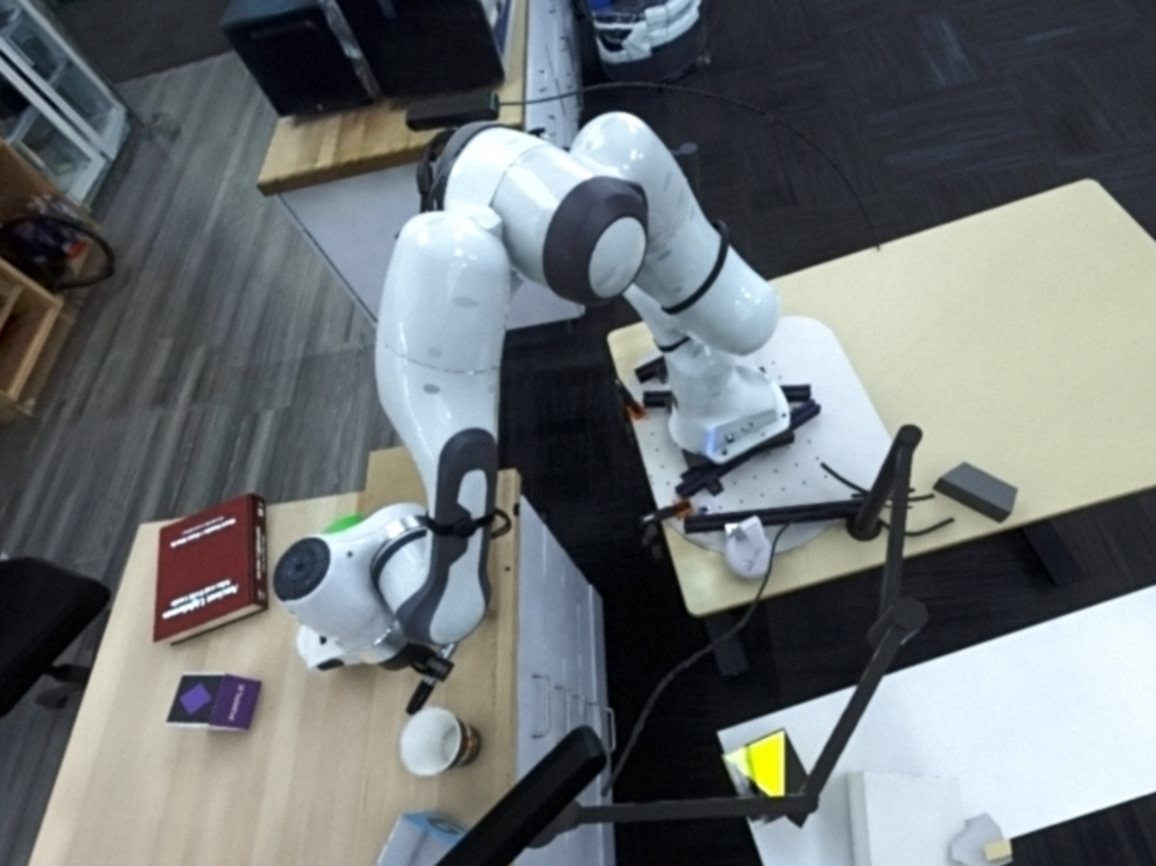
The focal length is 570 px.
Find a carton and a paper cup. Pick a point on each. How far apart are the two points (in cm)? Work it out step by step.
Carton: pixel (902, 817), depth ≈ 84.6 cm
Paper cup: pixel (449, 740), depth ≈ 88.1 cm
Gap across the image ≈ 68.7 cm
Depth gap = 88.1 − 84.6 = 3.5 cm
Straight-line distance = √(gap across the image² + depth gap²) = √(68.7² + 3.5²) = 68.8 cm
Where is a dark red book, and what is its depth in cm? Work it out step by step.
Position in the image: (203, 582)
Opposite edges: (208, 510), (211, 630)
Apparent size = √((211 − 208)² + (630 − 510)²) = 120 px
Actual size ≈ 24.0 cm
Distance = focal length × actual size ÷ apparent size = 570 × 24.0 ÷ 120 = 114.0 cm
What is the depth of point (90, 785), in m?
0.965
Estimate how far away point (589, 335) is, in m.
2.358
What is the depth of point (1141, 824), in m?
1.383
